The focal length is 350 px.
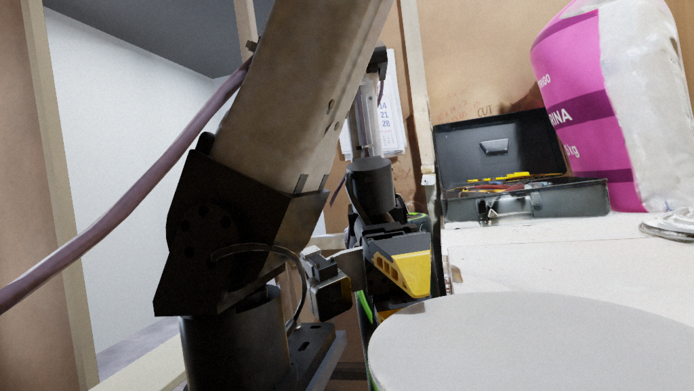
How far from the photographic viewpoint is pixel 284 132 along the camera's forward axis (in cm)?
17.3

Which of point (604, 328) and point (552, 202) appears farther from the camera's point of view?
point (552, 202)

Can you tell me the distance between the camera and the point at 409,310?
29.7 cm

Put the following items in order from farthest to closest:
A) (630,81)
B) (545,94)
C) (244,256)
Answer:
(545,94), (630,81), (244,256)

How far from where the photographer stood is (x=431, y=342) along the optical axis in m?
0.234

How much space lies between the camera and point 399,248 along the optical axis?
315mm

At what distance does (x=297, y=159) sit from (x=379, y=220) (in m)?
0.275

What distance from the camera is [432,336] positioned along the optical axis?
0.243 m

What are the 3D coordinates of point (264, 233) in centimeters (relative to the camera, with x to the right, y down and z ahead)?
(-4.1, 1.9, 17.3)

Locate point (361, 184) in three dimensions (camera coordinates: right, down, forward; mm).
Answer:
(17, -13, 414)

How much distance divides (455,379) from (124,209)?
18.3cm

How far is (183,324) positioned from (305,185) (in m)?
0.105

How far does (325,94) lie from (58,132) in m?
1.989

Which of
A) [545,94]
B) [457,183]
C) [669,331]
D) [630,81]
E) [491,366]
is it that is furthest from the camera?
[457,183]

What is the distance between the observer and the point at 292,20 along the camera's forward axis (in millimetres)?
173

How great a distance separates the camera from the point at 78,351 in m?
1.613

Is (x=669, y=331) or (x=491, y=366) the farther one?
(x=669, y=331)

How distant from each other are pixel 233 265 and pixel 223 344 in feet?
0.164

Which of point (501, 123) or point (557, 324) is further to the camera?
point (501, 123)

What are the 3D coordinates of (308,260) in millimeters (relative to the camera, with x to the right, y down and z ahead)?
(-42, 70, 373)

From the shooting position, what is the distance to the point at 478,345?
224mm

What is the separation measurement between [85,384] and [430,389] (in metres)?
2.067

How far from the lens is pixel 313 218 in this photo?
0.222 meters
